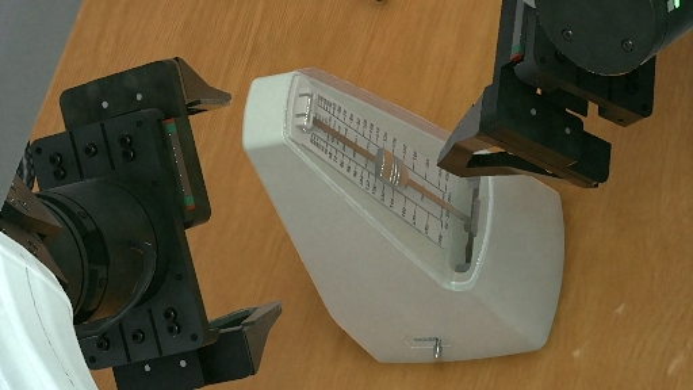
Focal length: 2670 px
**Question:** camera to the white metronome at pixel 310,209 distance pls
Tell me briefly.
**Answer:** The camera is separated from the white metronome at pixel 310,209 by 1.28 meters.

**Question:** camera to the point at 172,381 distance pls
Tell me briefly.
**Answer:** The camera is separated from the point at 172,381 by 1.15 meters.

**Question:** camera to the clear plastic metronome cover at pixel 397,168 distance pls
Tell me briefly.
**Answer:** The camera is separated from the clear plastic metronome cover at pixel 397,168 by 1.27 meters.

